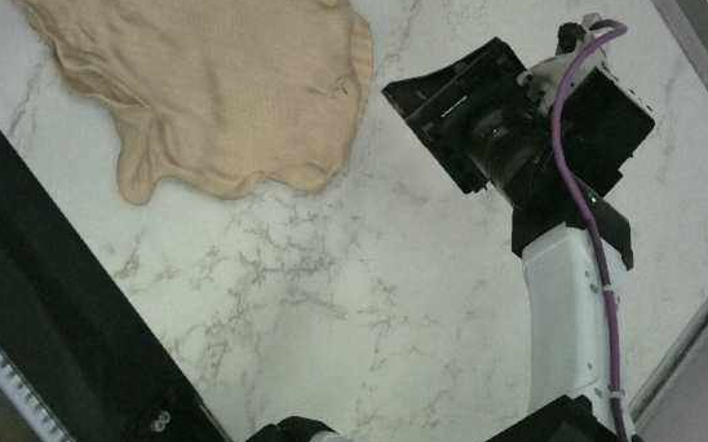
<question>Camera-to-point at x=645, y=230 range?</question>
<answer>1.89 meters</answer>
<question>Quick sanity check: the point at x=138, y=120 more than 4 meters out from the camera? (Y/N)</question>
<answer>N</answer>
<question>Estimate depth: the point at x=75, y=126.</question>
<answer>1.51 meters</answer>
